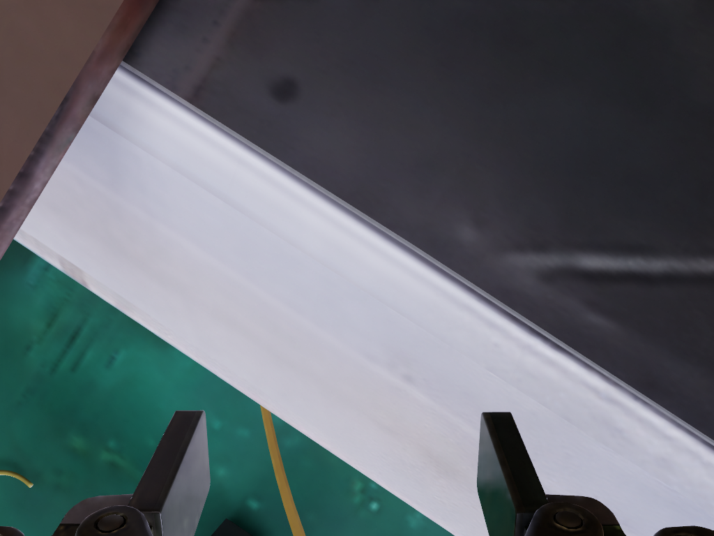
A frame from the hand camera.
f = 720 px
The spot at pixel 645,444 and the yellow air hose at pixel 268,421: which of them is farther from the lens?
the yellow air hose at pixel 268,421
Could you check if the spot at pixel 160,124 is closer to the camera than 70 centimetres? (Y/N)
Y
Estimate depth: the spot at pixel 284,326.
roughly 30.7 centimetres
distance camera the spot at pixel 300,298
roughly 28.2 centimetres
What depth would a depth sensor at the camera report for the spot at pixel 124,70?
roughly 26.5 centimetres
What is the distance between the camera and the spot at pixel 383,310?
roughly 25.6 centimetres
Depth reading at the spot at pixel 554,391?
roughly 24.5 centimetres
